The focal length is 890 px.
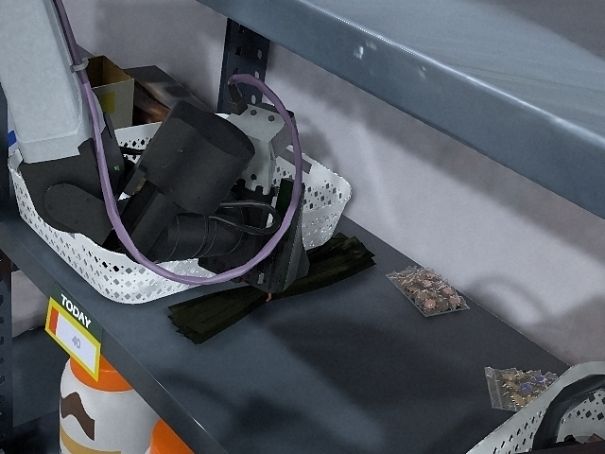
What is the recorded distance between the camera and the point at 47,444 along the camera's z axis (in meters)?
1.208

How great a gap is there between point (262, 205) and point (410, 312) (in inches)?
12.22

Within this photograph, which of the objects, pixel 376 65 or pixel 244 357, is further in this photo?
pixel 244 357

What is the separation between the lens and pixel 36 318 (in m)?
1.423

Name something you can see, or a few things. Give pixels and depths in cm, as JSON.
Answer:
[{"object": "clear packet", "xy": [412, 278], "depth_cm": 97.7}]

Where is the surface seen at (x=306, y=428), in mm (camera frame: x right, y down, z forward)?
(4, 174, 769)

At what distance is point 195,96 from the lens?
1324 millimetres

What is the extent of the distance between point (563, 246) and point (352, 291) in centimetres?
22.6

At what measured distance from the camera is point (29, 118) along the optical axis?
64.9 cm

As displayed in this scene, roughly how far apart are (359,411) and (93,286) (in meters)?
0.298

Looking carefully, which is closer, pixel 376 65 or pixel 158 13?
pixel 376 65

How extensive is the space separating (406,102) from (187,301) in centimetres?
44.3

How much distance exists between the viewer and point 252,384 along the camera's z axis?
80.9 cm

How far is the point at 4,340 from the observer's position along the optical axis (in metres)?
1.120

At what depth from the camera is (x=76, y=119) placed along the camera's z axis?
65.0 centimetres

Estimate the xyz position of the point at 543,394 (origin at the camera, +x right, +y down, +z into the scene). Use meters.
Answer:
(0.202, 0.141, 0.748)

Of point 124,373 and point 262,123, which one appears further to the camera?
point 124,373

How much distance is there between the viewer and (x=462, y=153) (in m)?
0.969
